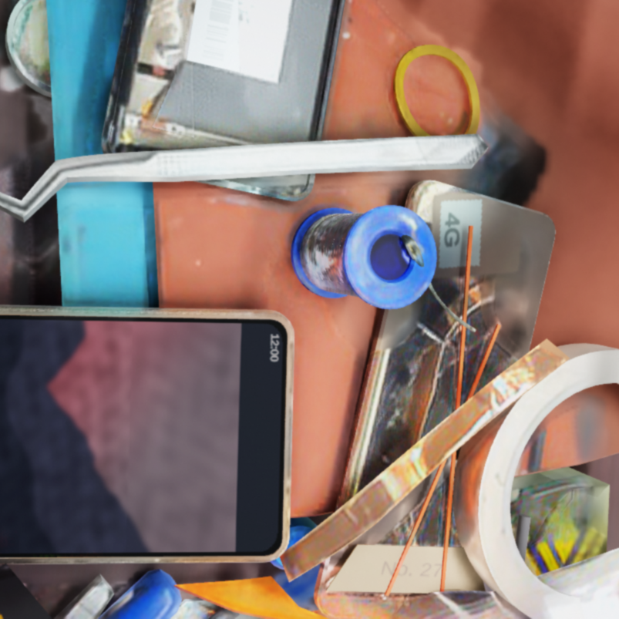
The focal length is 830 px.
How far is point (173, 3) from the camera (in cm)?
26.4
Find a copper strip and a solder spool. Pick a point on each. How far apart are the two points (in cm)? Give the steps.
Copper strip: at (428, 451), depth ≈ 27.7 cm
Solder spool: at (388, 249), depth ≈ 25.0 cm
Difference across the image ≈ 7.0 cm
Depth difference = 27.7 - 25.0 = 2.7 cm
Straight-line distance = √(difference across the image² + depth difference²) = √(7.0² + 2.7²) = 7.5 cm
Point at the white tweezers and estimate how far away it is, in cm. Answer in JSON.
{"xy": [175, 162], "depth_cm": 25.4}
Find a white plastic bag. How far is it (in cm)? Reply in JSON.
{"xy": [608, 597], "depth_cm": 29.9}
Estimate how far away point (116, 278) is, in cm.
27.0
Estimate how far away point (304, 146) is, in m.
0.270
